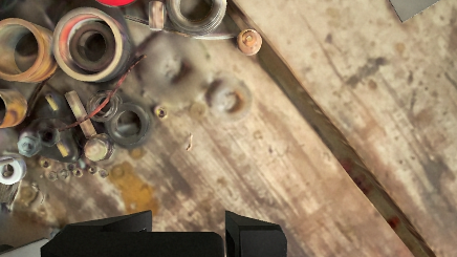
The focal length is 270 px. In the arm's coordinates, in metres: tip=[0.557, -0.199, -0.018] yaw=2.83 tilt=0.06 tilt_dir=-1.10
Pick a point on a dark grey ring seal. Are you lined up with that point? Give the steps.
Dark grey ring seal: at (113, 130)
Where the gripper would land: (192, 207)
Gap right in the image ≈ -0.056 m
Gap up in the image ≈ 0.061 m
Image right, in the arm's axes = (cos(yaw), sin(yaw)) = (cos(2.83), sin(2.83)) = (-0.952, 0.307)
Image up, in the arm's axes = (-sin(yaw), cos(yaw)) = (-0.307, -0.952)
Move = gap right · image right + gap up · image up = -0.056 · (-0.952, 0.307) + 0.061 · (-0.307, -0.952) = (0.035, -0.075) m
Target = tip + move = (0.557, -0.199) + (0.035, -0.075) = (0.592, -0.274) m
Distance to move = √(0.035² + (-0.075)²) = 0.083 m
Lined up (within 0.02 m)? 0.083 ≥ 0.02, so no
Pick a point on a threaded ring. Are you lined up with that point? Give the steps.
Threaded ring: at (199, 25)
Where the gripper would land: (192, 207)
Gap right in the image ≈ 0.009 m
Gap up in the image ≈ 0.135 m
Image right, in the arm's axes = (cos(yaw), sin(yaw)) = (cos(2.83), sin(2.83)) = (-0.952, 0.307)
Image up, in the arm's axes = (-sin(yaw), cos(yaw)) = (-0.307, -0.952)
Move = gap right · image right + gap up · image up = 0.009 · (-0.952, 0.307) + 0.135 · (-0.307, -0.952) = (-0.050, -0.126) m
Target = tip + move = (0.557, -0.199) + (-0.050, -0.126) = (0.507, -0.325) m
Distance to move = √((-0.050)² + (-0.126)²) = 0.136 m
Lined up (within 0.02 m)? 0.136 ≥ 0.02, so no
